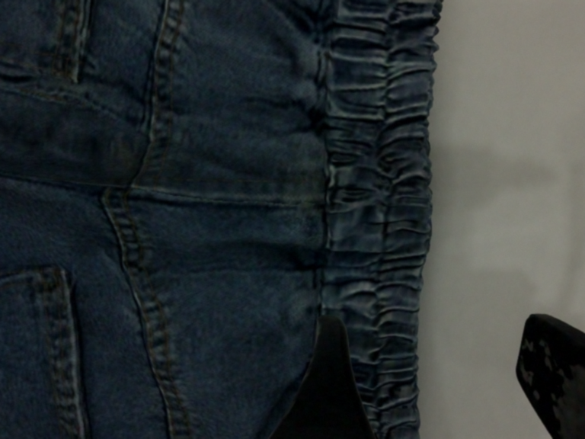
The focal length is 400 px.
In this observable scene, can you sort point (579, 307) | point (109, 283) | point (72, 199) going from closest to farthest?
point (72, 199) → point (109, 283) → point (579, 307)

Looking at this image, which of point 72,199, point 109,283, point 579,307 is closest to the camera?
point 72,199

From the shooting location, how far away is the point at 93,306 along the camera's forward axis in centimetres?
16.2

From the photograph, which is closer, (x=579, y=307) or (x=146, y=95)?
(x=146, y=95)

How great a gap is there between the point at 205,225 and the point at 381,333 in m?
0.079

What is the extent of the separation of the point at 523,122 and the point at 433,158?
42mm

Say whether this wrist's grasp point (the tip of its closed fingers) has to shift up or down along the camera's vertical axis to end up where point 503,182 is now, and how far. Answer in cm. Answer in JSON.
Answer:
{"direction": "up", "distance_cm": 5.2}

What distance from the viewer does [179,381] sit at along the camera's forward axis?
0.152 m

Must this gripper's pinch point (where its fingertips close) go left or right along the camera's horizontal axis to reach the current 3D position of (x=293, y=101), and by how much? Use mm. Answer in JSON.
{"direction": "left", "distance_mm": 39}

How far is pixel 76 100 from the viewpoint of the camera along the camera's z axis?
0.525 ft

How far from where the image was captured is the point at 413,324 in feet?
0.520

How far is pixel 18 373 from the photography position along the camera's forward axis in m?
0.165

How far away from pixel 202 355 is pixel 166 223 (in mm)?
52

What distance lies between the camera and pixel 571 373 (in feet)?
0.324

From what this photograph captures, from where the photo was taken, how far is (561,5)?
0.174 m

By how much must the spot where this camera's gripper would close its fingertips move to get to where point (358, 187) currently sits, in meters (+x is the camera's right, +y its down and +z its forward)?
(-0.016, -0.048, 0.027)

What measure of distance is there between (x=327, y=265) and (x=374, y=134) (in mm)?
51

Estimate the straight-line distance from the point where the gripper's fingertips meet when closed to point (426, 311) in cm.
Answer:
6.3

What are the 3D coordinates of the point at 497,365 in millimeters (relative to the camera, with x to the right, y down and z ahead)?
(90, 64, 180)

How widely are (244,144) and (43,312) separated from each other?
0.109 m

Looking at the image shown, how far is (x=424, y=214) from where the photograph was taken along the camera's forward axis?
5.85 inches

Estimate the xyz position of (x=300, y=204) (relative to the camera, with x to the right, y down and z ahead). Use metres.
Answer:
(0.003, -0.005, 0.142)

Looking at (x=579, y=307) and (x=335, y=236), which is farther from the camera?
(x=579, y=307)

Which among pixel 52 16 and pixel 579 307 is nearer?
pixel 52 16

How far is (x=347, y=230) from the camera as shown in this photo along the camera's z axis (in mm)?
146

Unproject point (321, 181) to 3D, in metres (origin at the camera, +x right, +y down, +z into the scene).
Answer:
(0.010, -0.013, 0.144)

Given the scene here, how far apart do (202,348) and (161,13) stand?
0.125 metres
